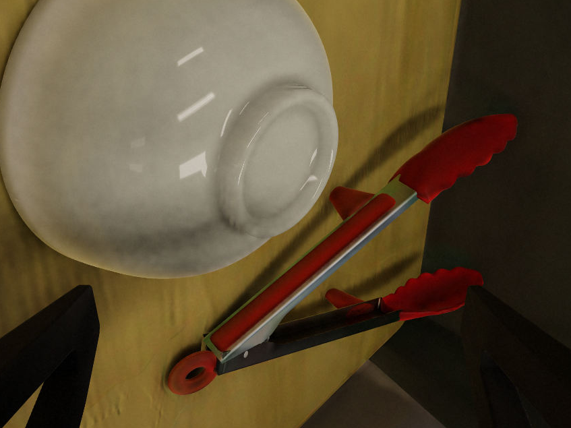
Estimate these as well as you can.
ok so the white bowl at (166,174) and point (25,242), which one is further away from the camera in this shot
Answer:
Point (25,242).
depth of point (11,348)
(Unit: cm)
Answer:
Around 10.9 cm.
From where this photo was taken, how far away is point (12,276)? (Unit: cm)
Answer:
Around 21.3 cm.
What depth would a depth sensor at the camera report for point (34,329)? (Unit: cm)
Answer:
Around 11.7 cm.
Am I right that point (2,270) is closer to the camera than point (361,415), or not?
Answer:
Yes.
